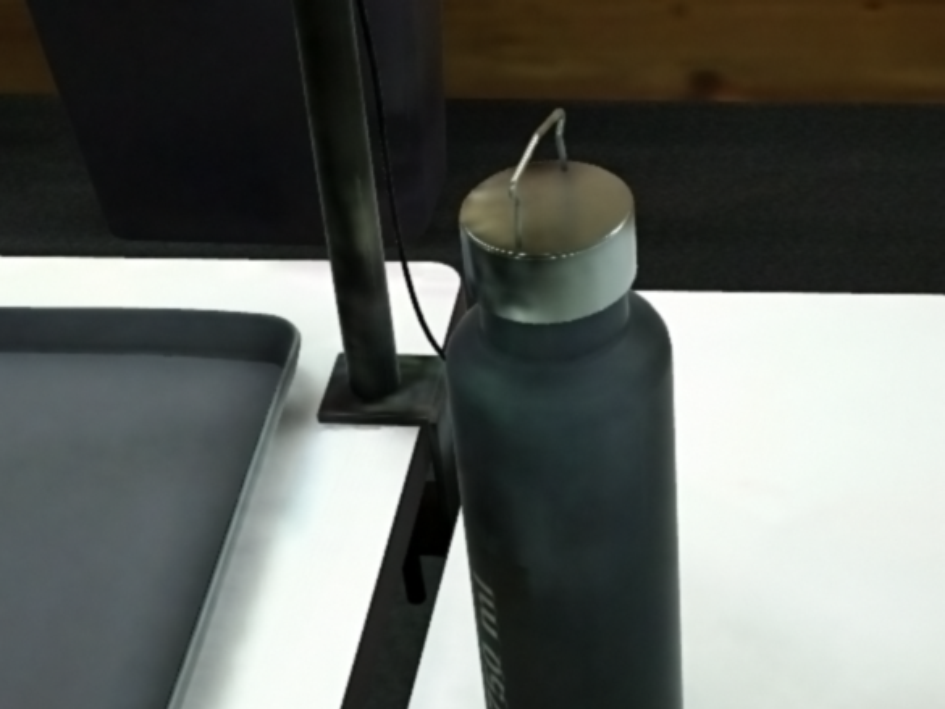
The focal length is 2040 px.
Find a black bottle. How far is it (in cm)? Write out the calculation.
Position in the image: (567, 633)
Edge pixels: (471, 588), (678, 568)
Size in the image = √((678 − 471)² + (588 − 568)²) = 208 px
Real size ≈ 6.9 cm
Distance = focal length × real size ÷ size in the image = 2040 × 6.9 ÷ 208 = 67.7 cm
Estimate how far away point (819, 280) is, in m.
2.233
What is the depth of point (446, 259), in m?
2.363
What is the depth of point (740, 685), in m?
0.808
